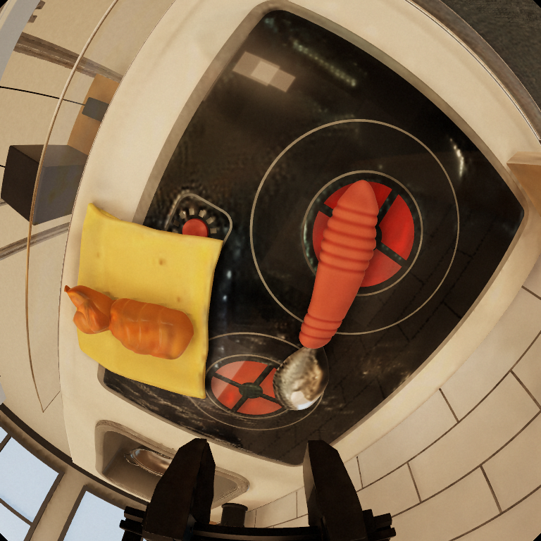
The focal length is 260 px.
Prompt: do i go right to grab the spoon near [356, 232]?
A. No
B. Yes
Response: B

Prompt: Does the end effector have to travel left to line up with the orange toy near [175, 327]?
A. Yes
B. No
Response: A

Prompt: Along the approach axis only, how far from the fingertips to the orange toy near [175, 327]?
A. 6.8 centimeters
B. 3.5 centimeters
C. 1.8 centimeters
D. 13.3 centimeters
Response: B

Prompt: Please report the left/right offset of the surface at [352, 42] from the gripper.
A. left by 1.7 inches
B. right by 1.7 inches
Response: B

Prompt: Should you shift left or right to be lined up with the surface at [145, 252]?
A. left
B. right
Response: A

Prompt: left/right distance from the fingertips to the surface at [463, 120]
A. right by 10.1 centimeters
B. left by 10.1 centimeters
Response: A

